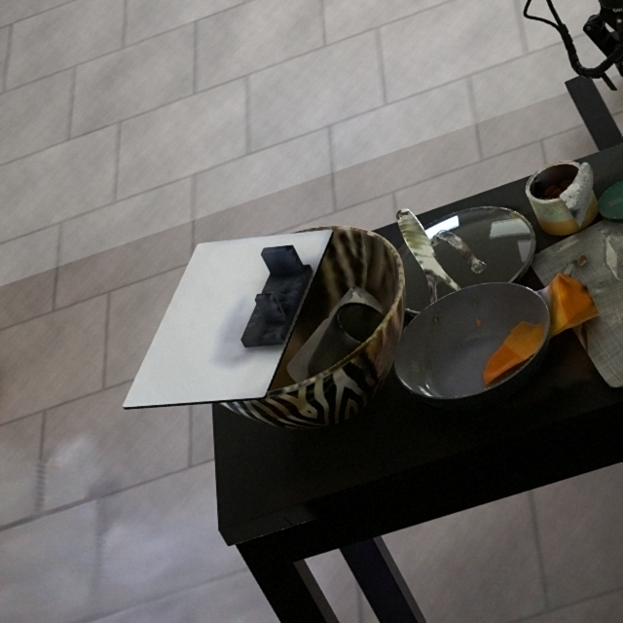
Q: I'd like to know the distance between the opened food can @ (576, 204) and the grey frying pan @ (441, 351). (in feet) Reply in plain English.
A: Around 0.9 feet.
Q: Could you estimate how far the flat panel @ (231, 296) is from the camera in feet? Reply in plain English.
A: I'd estimate 9.9 feet.
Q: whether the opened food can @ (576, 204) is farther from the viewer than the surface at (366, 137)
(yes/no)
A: No.
